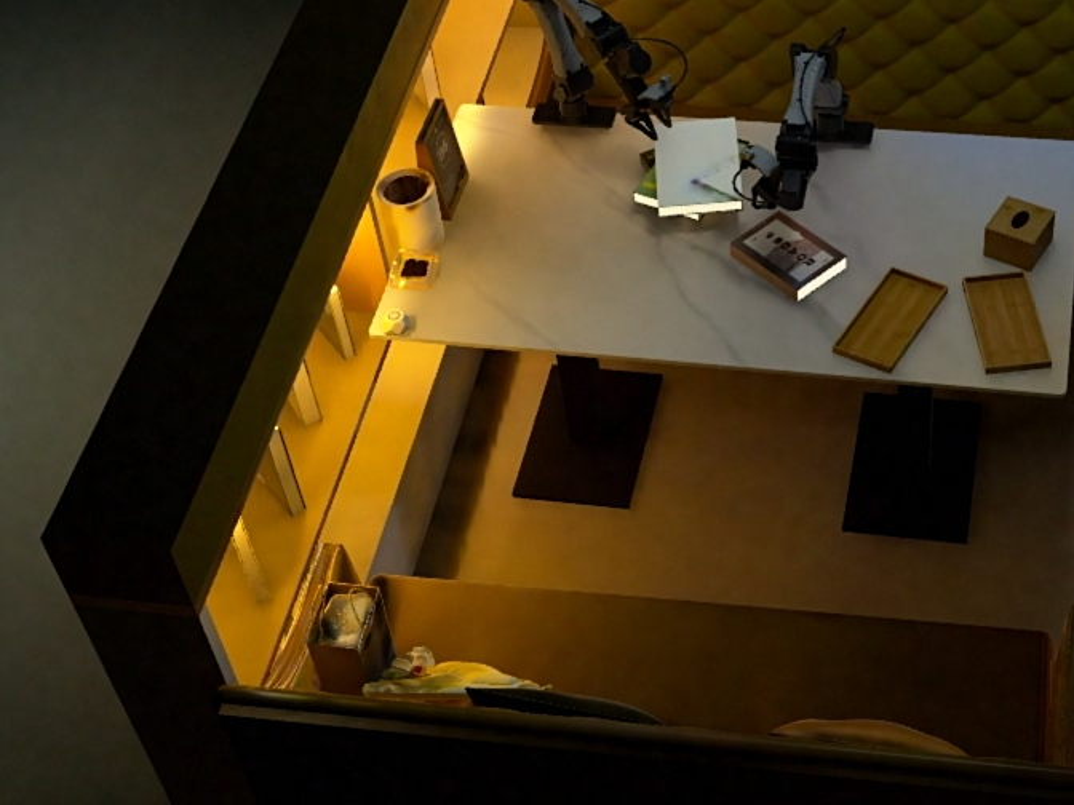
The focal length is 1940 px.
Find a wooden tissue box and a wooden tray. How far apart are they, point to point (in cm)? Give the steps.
Wooden tissue box: pixel (1025, 221), depth ≈ 427.1 cm
Wooden tray: pixel (996, 334), depth ≈ 408.2 cm
Difference across the image ≈ 27.4 cm
Depth difference = 427.1 − 408.2 = 18.9 cm
Distance = √(difference across the image² + depth difference²) = √(27.4² + 18.9²) = 33.3 cm
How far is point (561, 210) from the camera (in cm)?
448.6
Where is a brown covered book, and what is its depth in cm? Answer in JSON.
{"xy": [812, 257], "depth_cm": 424.7}
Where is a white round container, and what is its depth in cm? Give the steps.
Position in the image: (403, 208)
Edge pixels: (401, 169), (417, 250)
Apparent size = √((417 − 401)² + (250 − 169)²) = 83 px
Actual size ≈ 18.6 cm
Distance = focal length × actual size / apparent size = 1940 × 18.6 / 83 = 434.7 cm
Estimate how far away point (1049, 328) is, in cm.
408.9
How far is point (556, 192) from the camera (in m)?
4.530
